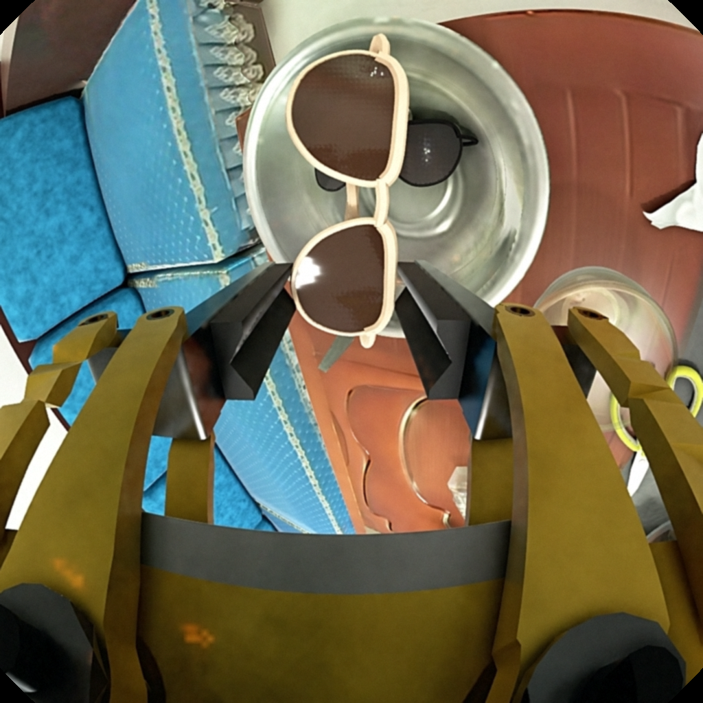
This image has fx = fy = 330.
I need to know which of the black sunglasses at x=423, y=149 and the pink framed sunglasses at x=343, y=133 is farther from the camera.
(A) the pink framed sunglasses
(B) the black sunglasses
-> B
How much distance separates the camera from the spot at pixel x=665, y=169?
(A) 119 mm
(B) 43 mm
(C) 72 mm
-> A
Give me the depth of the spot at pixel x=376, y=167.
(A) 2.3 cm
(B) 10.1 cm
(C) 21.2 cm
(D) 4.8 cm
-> B
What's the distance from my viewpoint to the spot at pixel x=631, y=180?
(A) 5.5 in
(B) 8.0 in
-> A
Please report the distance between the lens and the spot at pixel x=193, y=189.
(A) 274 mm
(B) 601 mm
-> B
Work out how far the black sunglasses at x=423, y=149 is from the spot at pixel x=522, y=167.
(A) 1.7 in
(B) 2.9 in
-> B
